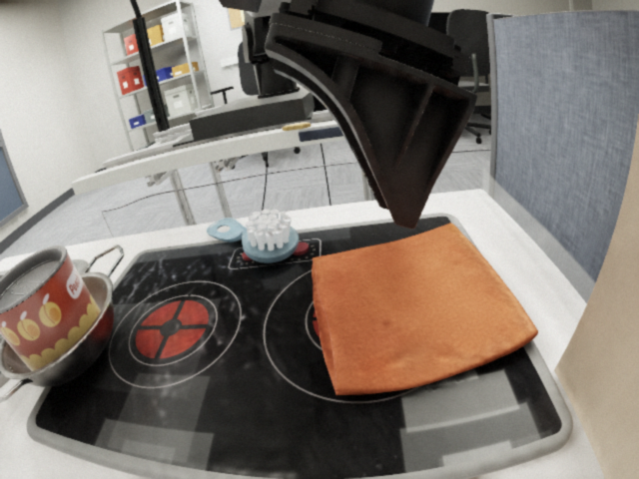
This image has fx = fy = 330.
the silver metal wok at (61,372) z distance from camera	12.5 cm
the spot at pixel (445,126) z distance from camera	15.6 cm
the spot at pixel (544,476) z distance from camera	8.1 cm
